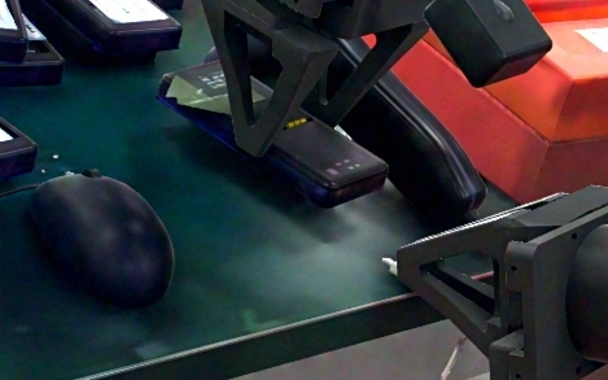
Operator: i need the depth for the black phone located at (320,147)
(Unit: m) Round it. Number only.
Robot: 0.85
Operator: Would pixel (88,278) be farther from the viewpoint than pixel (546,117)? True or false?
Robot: False
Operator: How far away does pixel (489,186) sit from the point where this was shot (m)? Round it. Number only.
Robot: 0.93
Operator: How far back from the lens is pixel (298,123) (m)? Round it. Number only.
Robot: 0.86
